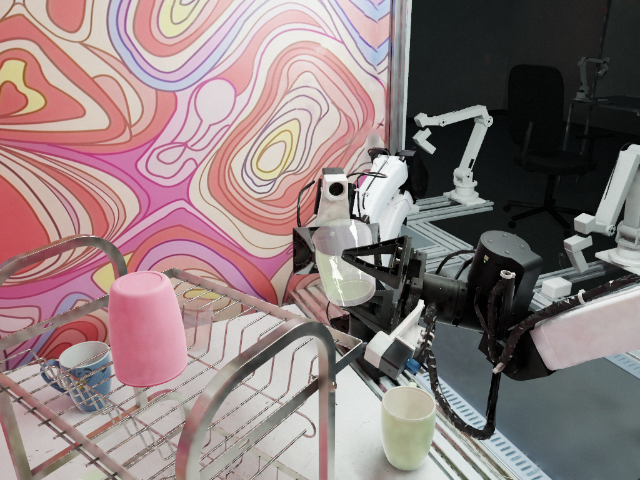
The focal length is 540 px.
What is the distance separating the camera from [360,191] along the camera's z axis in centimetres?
99.1

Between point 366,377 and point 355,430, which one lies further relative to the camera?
point 366,377

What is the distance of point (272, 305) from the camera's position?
24.01 inches

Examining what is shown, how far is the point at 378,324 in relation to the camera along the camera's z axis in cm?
70.2

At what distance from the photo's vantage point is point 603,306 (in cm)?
51.4

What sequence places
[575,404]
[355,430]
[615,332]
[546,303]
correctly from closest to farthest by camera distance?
[615,332] < [355,430] < [575,404] < [546,303]

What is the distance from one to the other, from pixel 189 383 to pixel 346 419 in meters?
0.31

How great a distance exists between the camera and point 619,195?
1.22 metres

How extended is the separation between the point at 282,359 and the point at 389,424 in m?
0.35

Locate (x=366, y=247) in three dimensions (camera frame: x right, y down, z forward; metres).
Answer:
(0.057, 0.010, 0.659)

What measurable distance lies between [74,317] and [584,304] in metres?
0.55

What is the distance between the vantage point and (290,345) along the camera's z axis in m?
1.12

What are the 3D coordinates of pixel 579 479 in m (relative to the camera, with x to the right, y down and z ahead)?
(0.384, 0.353, 0.796)

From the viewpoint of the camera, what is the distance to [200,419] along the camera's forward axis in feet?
1.15

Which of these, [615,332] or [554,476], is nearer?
[615,332]

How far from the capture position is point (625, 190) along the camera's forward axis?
1.22 meters

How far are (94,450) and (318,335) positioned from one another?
19.1 centimetres
